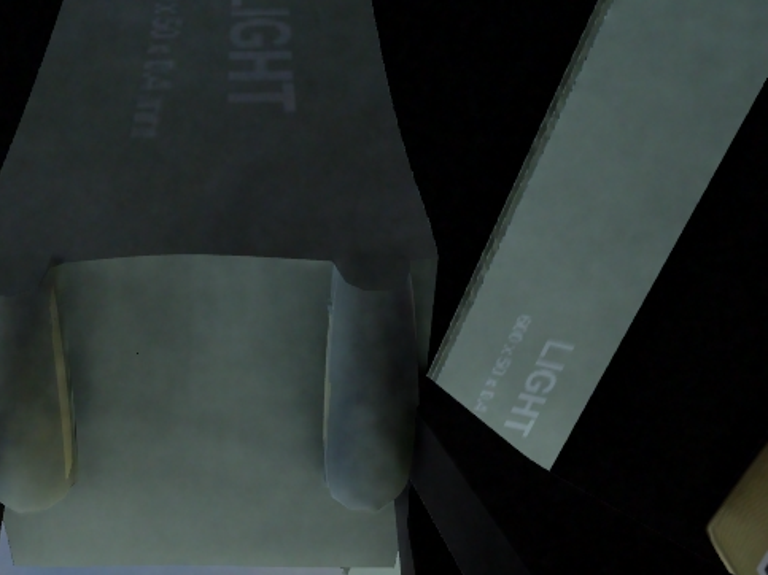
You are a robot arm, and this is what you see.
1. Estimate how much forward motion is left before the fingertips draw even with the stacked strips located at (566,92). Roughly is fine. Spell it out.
Sixteen centimetres
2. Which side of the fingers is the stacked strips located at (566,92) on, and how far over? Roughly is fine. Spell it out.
Right by nine centimetres
